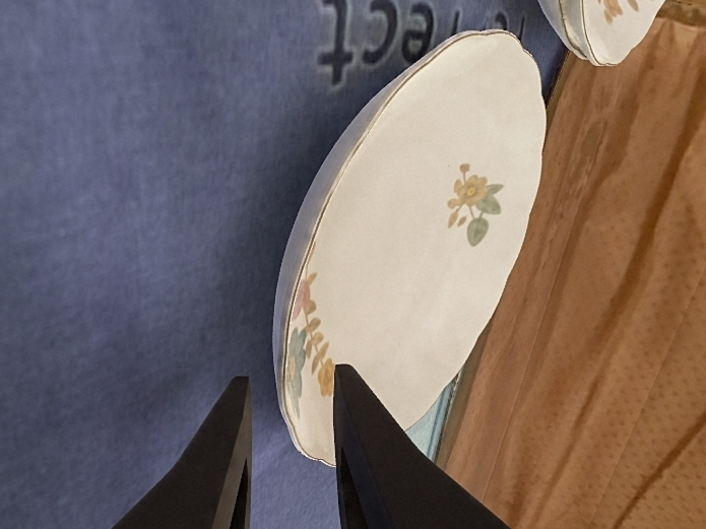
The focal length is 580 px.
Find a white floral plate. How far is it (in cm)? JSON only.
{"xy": [410, 202], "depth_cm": 15.9}
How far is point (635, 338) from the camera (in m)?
0.29
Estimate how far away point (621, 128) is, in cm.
25.7
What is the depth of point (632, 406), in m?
0.31
